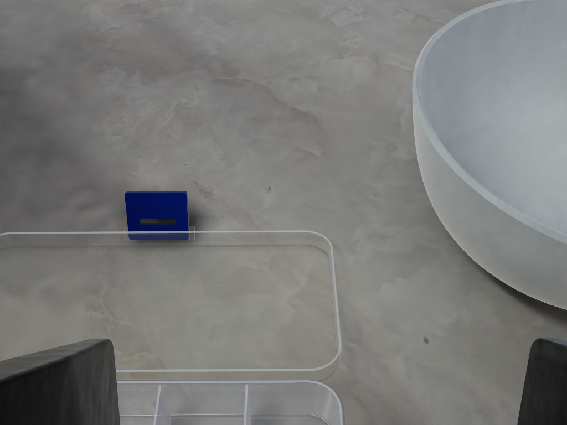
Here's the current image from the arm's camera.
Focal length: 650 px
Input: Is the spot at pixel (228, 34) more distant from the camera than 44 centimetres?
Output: no
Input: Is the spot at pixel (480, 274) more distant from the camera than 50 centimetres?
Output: no
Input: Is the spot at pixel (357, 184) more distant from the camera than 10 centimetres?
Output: yes
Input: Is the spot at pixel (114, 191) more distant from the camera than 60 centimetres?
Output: no
